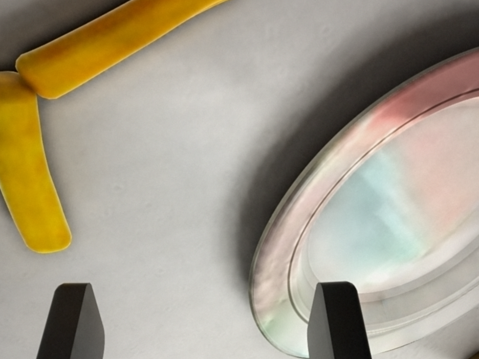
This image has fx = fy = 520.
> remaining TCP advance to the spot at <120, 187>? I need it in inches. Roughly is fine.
2 inches
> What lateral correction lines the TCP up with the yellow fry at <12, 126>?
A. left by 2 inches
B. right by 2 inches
A
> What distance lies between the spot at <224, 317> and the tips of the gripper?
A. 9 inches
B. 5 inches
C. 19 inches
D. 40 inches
B
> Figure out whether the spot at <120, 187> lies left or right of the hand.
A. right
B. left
B
